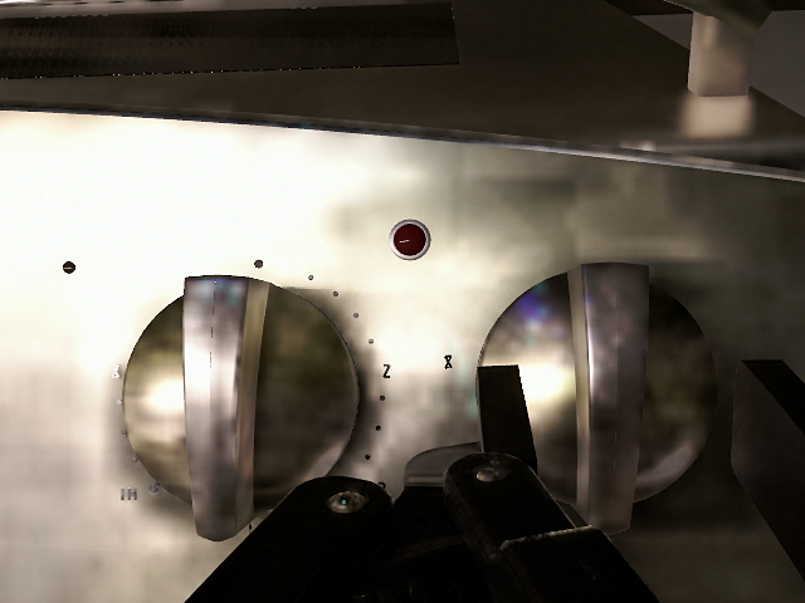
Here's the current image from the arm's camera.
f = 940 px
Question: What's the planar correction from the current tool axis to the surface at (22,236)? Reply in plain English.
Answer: Approximately 131 millimetres to the left and 17 millimetres up.

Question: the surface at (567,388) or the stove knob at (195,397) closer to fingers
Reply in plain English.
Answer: That's the surface at (567,388).

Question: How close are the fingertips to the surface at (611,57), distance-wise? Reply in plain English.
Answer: 293 millimetres.

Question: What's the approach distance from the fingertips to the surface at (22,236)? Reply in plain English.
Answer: Roughly 59 millimetres.

